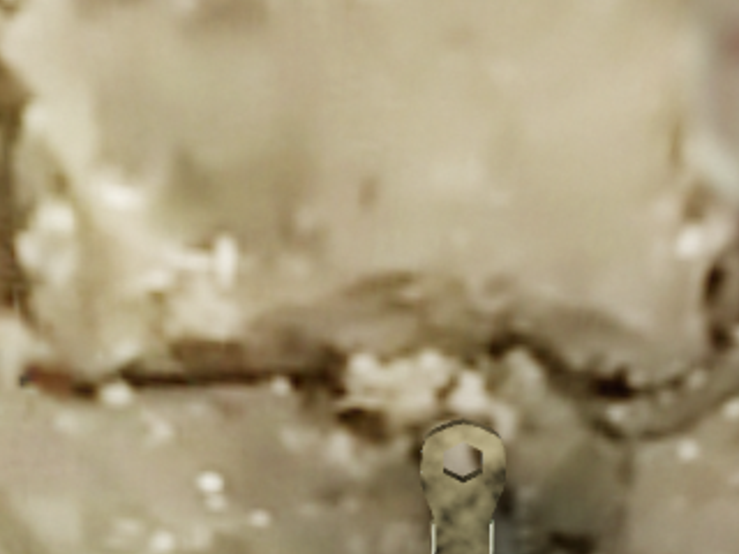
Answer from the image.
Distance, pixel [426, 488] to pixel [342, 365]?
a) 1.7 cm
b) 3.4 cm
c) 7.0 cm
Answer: b) 3.4 cm
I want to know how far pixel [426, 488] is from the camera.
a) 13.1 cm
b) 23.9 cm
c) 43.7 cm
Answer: a) 13.1 cm
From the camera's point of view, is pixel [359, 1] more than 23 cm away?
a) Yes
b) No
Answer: b) No
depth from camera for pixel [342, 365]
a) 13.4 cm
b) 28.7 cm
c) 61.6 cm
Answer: a) 13.4 cm
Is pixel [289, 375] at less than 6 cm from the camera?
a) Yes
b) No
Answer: b) No
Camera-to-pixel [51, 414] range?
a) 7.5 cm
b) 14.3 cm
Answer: b) 14.3 cm
